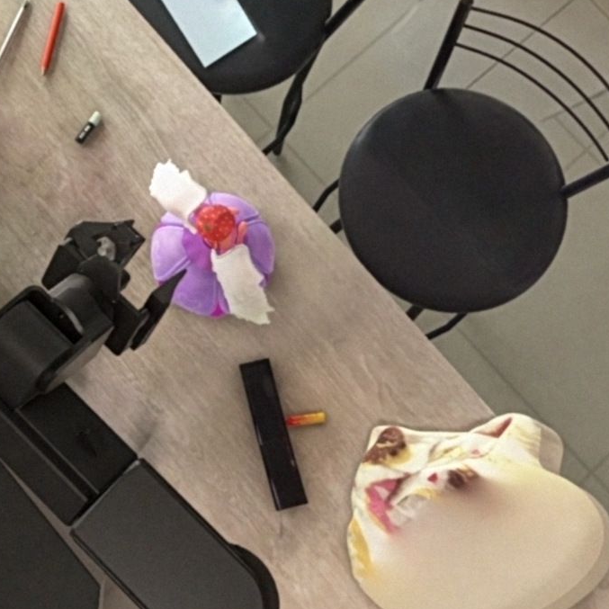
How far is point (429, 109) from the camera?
173.0 cm

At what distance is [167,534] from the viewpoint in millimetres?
939

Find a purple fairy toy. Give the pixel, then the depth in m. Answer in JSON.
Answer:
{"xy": [237, 246], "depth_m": 1.162}

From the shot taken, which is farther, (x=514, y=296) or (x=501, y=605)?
(x=514, y=296)

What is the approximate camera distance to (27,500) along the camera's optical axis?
6.713ft

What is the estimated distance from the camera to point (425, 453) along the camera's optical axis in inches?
52.20

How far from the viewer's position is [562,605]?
1.34m

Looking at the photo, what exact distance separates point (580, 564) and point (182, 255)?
22.07 inches

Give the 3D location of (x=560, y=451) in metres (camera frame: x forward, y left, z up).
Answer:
(1.368, -0.292, -0.166)

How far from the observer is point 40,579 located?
2.03 meters

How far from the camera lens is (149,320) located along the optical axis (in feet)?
3.40

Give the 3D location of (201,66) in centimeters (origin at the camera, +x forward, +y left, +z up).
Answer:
(169.4, 15.3, 35.4)

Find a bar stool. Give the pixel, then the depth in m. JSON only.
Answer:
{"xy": [461, 174], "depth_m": 1.712}

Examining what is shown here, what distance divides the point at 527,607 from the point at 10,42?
0.88m

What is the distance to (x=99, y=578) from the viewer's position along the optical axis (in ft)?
6.92

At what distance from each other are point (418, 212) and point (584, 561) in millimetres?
570

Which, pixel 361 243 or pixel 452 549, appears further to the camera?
pixel 361 243

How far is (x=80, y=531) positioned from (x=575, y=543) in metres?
0.63

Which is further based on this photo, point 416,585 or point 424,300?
point 424,300
